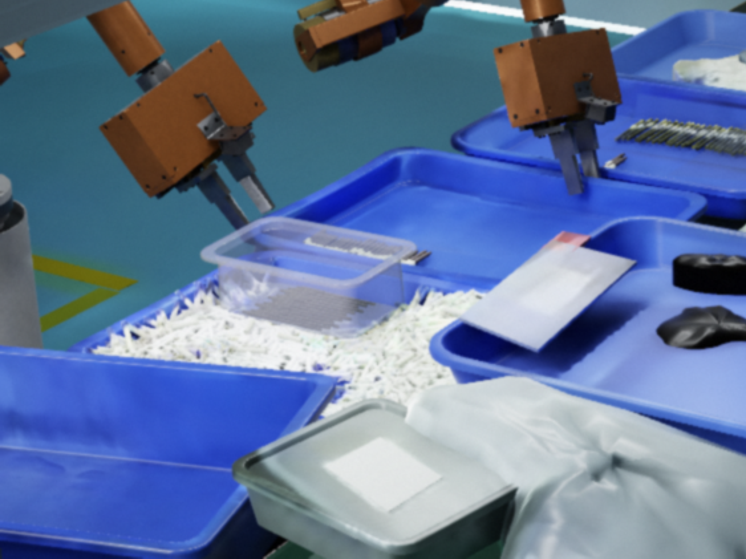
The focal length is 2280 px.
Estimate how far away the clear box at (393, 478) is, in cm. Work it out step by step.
True size: about 18.7 cm
Edges: (233, 478), (503, 478)
Size in pixels = 503 - 233 = 270 px
Distance = focal length * true size / size in pixels = 2280 * 18.7 / 270 = 157.9 cm
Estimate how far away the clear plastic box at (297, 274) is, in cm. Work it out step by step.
True size: about 19.0 cm
Edges: (200, 256), (403, 295)
Size in pixels = sqrt((403 - 200)^2 + (295 - 256)^2) = 207 px
Distance = focal length * true size / size in pixels = 2280 * 19.0 / 207 = 209.3 cm
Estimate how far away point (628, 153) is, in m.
2.542
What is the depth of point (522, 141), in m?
2.595
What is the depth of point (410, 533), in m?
1.510
